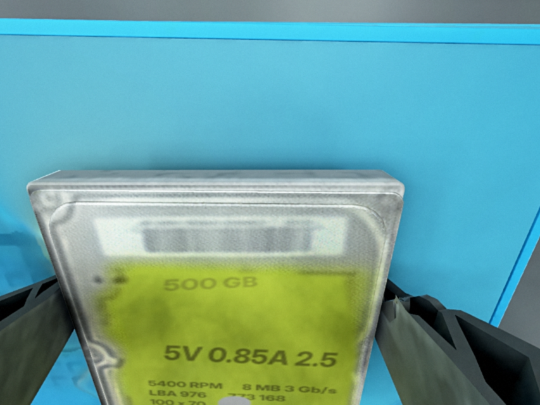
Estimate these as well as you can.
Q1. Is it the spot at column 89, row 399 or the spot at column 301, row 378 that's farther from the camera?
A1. spot at column 89, row 399

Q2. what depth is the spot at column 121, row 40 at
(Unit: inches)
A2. 2.3

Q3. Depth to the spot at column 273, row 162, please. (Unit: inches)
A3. 2.8

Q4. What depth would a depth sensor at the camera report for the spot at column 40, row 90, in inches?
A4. 2.4

